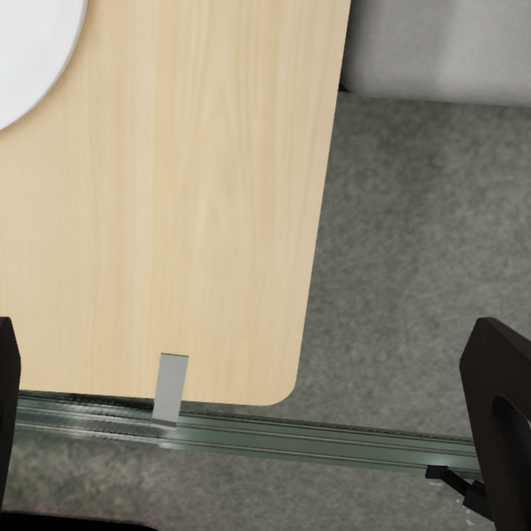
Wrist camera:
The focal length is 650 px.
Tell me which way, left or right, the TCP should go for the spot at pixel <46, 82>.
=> Left, as far as I can tell.
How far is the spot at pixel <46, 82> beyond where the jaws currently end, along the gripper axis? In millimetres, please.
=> Roughly 266 mm.
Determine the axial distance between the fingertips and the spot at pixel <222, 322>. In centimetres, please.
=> That'd be 22.9 cm.
